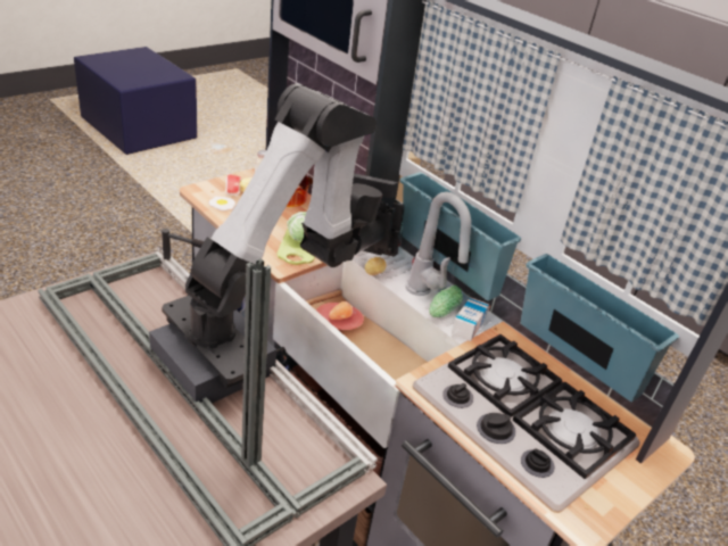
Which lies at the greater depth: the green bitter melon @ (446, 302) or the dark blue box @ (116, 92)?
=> dark blue box
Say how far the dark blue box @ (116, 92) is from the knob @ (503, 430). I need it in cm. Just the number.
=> 212.0
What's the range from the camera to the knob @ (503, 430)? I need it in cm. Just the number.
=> 104.2
